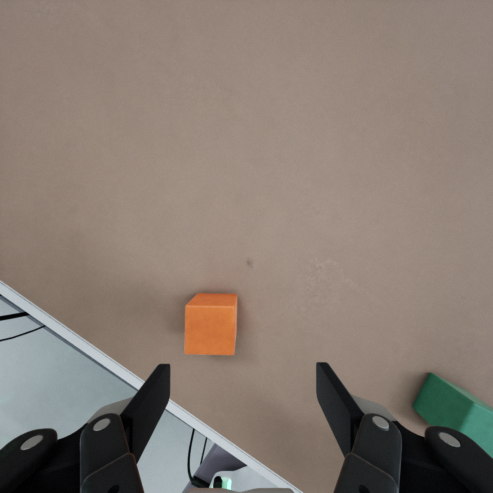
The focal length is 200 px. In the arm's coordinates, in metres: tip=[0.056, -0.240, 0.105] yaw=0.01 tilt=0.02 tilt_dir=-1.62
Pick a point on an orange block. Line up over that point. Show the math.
Orange block: pixel (207, 326)
Going straight down, the gripper lands at: (245, 308)
Offset right in the image ~ -0.037 m
Offset up in the image ~ -0.002 m
Image right, in the arm's axes = (cos(yaw), sin(yaw)) = (cos(0.01), sin(0.01)) = (1.000, 0.010)
Image up, in the arm's axes = (-sin(yaw), cos(yaw)) = (-0.010, 1.000)
Move = offset right * image right + offset up * image up = -0.037 * (1.000, 0.010) + (-0.002) * (-0.010, 1.000) = (-0.037, -0.002) m
Target = tip + move = (0.056, -0.240) + (-0.037, -0.002) = (0.019, -0.242) m
Length of the move = sqrt((-0.037)**2 + (-0.002)**2) = 0.037 m
Lined up before moving (within 0.02 m)? 0.037 >= 0.02, so no
